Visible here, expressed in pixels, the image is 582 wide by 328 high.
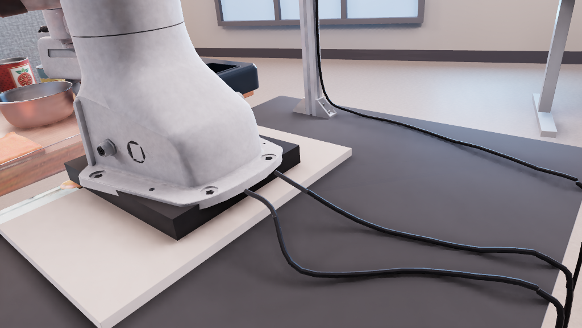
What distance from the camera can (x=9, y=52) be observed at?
83.2 cm

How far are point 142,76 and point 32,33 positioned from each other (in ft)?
2.179

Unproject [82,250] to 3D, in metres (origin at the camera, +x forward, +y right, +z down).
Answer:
(0.345, -0.178, 0.074)

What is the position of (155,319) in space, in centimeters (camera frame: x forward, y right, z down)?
(28.3, -9.5, 10.9)

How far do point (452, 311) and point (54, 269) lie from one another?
30.3 centimetres

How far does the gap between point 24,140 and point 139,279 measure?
40.2 centimetres

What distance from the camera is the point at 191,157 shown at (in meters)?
0.359

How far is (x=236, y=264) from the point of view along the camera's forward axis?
1.078 ft

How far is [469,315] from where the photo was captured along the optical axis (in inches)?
10.45

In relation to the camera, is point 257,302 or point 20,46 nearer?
point 257,302

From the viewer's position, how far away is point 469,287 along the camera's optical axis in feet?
0.943

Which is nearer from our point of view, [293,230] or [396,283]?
[396,283]

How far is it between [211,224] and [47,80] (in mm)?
648

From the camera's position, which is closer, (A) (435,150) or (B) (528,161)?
(B) (528,161)

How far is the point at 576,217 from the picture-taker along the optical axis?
1.148 feet

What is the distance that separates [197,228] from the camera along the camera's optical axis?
1.183ft

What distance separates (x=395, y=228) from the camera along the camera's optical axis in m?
0.355
